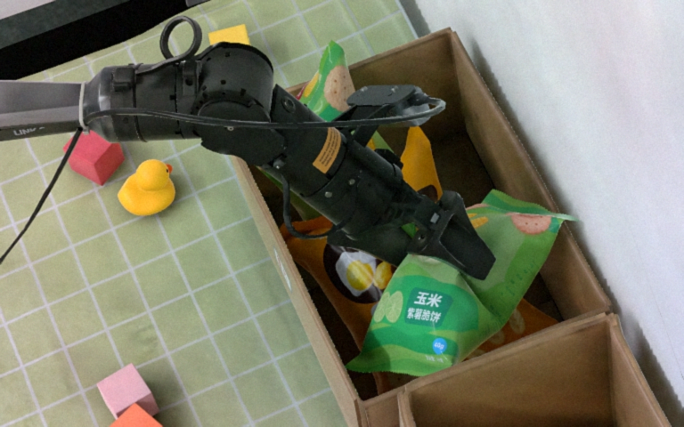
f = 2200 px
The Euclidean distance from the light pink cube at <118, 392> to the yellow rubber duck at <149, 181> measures 0.2m.
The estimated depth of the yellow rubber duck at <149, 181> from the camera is 1.9m.
